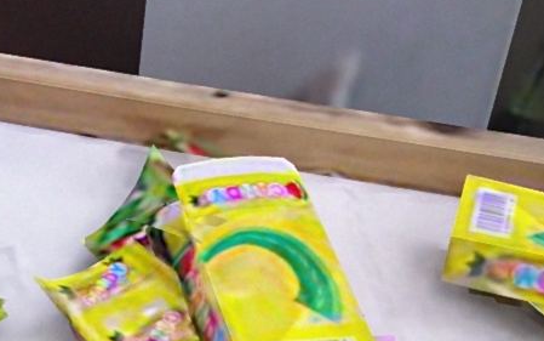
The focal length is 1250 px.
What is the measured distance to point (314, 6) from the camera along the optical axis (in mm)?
1704

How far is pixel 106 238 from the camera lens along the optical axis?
0.516 metres

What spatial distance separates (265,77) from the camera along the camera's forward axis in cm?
176.1

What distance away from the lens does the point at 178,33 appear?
1.734 metres

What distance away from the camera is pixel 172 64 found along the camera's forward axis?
5.770 ft

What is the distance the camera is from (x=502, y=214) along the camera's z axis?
0.528 meters

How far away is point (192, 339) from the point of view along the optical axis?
18.41 inches

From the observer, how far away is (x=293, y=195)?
515 mm

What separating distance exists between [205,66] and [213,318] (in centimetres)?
131.5

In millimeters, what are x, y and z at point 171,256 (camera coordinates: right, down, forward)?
(-40, 34, 495)

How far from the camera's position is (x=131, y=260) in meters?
0.495

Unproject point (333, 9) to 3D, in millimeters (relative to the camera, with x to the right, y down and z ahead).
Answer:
(83, -217, 1705)

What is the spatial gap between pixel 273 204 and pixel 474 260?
84 mm

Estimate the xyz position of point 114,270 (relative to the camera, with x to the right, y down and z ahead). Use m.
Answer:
(-0.062, 0.039, 0.489)
